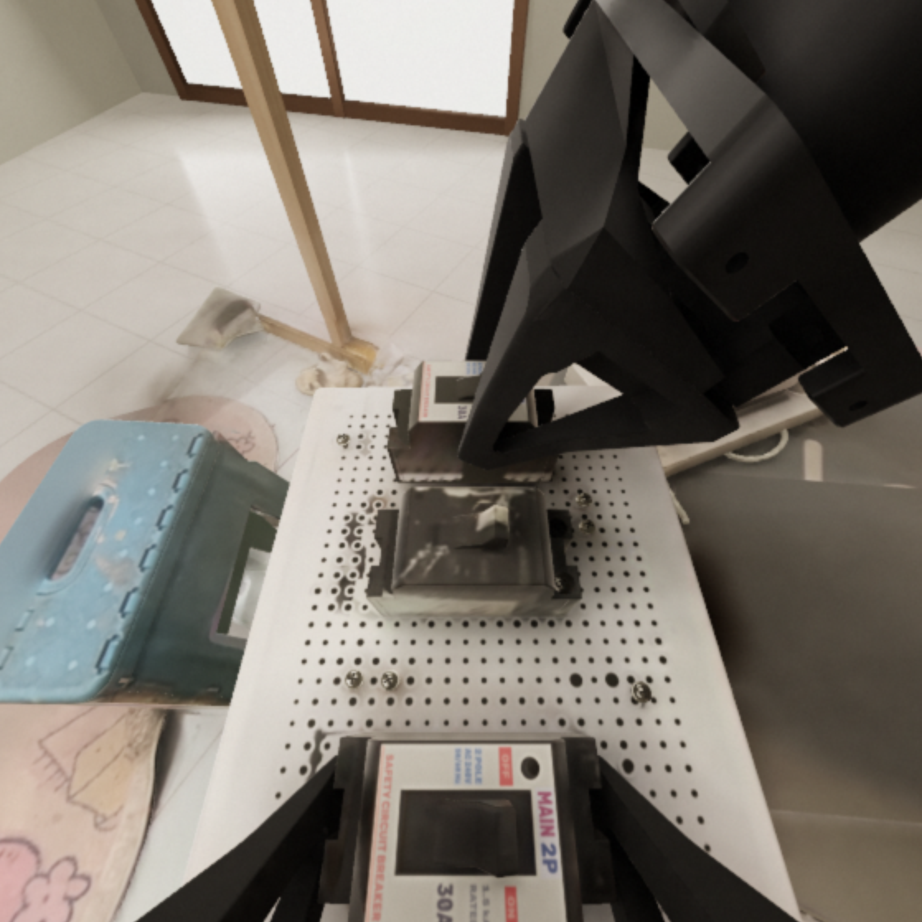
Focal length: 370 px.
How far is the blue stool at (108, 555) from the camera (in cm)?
32.8
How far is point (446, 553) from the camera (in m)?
0.102
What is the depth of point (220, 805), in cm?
10.6
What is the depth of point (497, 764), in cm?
7.9
